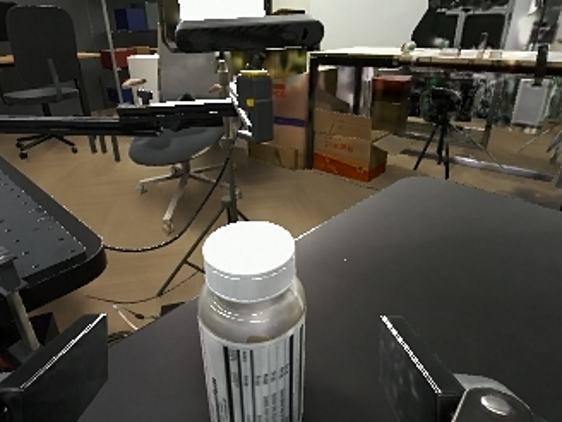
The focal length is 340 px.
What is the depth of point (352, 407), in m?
0.19
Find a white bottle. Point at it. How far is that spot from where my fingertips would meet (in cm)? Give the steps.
Where the fingertips would meet: at (245, 326), depth: about 12.1 cm
White bottle: at (244, 338), depth: about 13.7 cm
Ahead = object depth - fingertip depth = 13.7 - 12.1 = 1.6 cm
Right of the fingertips: about -0.2 cm
Down from the fingertips: about 1.2 cm
Straight-line distance = sqrt(ahead^2 + right^2 + down^2) = sqrt(1.6^2 + (-0.2)^2 + 1.2^2) = 2.0 cm
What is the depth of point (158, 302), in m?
1.28
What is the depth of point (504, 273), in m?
0.29
